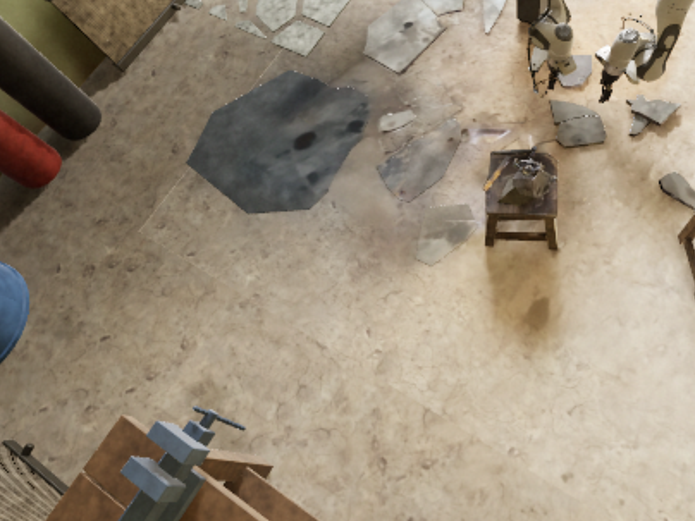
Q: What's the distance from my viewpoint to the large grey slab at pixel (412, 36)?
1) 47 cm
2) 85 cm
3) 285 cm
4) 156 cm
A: 3)
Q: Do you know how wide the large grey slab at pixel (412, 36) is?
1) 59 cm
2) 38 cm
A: 2)
